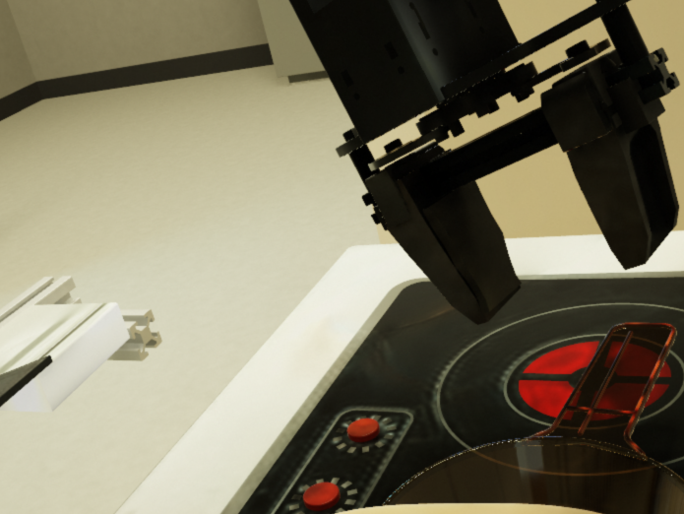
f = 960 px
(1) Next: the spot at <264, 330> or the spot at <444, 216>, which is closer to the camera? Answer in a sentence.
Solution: Looking at the spot at <264, 330> and the spot at <444, 216>, the camera sits closer to the spot at <444, 216>.
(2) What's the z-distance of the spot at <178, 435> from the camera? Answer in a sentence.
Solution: In camera coordinates, the spot at <178, 435> has a depth of 1.7 m.
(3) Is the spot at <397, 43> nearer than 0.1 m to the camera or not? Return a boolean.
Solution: False
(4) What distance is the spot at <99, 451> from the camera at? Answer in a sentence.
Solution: The depth of the spot at <99, 451> is 1.7 m.
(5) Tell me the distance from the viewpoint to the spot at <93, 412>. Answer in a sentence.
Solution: The spot at <93, 412> has a depth from the camera of 1.8 m.
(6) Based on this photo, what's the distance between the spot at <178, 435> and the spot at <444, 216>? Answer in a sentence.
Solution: The spot at <444, 216> lies at a distance from the spot at <178, 435> of about 1.5 m.
